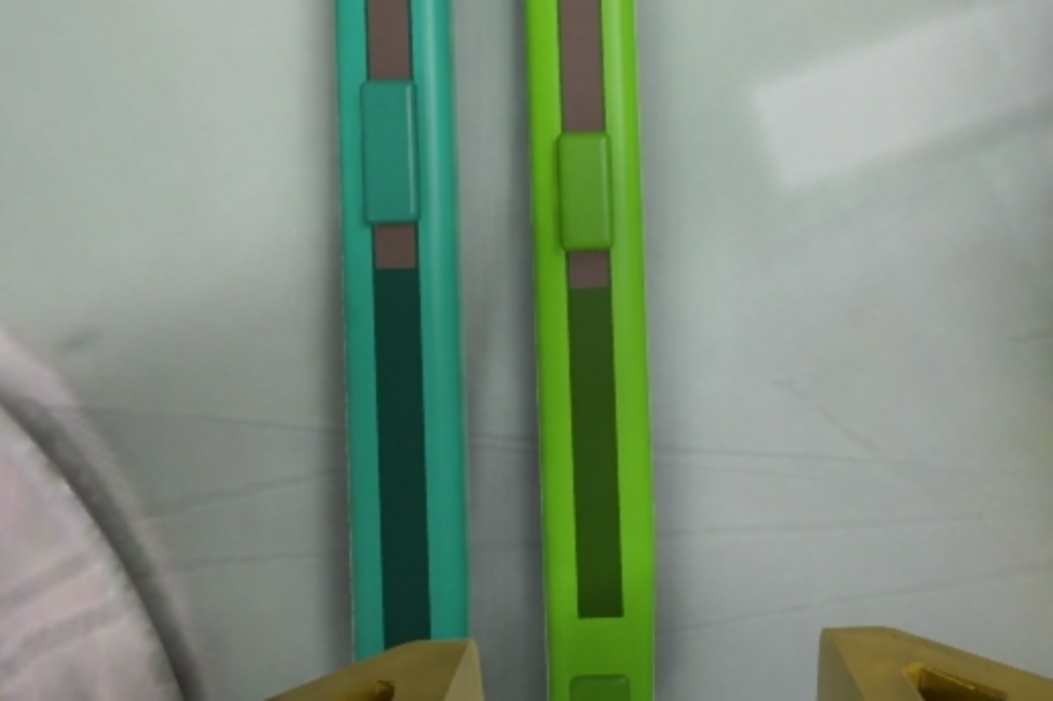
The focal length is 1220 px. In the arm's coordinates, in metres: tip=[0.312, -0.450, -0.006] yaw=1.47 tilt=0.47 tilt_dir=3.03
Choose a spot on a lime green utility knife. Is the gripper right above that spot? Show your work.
Lime green utility knife: at (596, 525)
Where the gripper would land: (640, 546)
Offset right in the picture ~ -0.005 m
Offset up in the picture ~ 0.002 m
Picture right, in the arm's axes = (cos(yaw), sin(yaw)) = (cos(1.47), sin(1.47)) = (0.101, 0.995)
Picture up, in the arm's axes = (-sin(yaw), cos(yaw)) = (-0.995, 0.101)
Move = offset right * picture right + offset up * picture up = -0.005 * (0.101, 0.995) + 0.002 * (-0.995, 0.101) = (-0.002, -0.005) m
Goal = tip + move = (0.312, -0.450) + (-0.002, -0.005) = (0.310, -0.455) m
Length of the move = sqrt((-0.002)**2 + (-0.005)**2) = 0.005 m
Lined up (within 0.02 m)? 0.005 < 0.02, so yes
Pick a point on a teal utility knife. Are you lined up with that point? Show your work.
Teal utility knife: at (405, 559)
Where the gripper would land: (640, 546)
Offset right in the picture ~ -0.027 m
Offset up in the picture ~ -0.001 m
Picture right, in the arm's axes = (cos(yaw), sin(yaw)) = (cos(1.47), sin(1.47)) = (0.101, 0.995)
Picture up, in the arm's axes = (-sin(yaw), cos(yaw)) = (-0.995, 0.101)
Move = offset right * picture right + offset up * picture up = -0.027 * (0.101, 0.995) + (-0.001) * (-0.995, 0.101) = (-0.002, -0.027) m
Goal = tip + move = (0.312, -0.450) + (-0.002, -0.027) = (0.310, -0.477) m
Length of the move = sqrt((-0.002)**2 + (-0.027)**2) = 0.027 m
Lined up (within 0.02 m)? 0.027 >= 0.02, so no
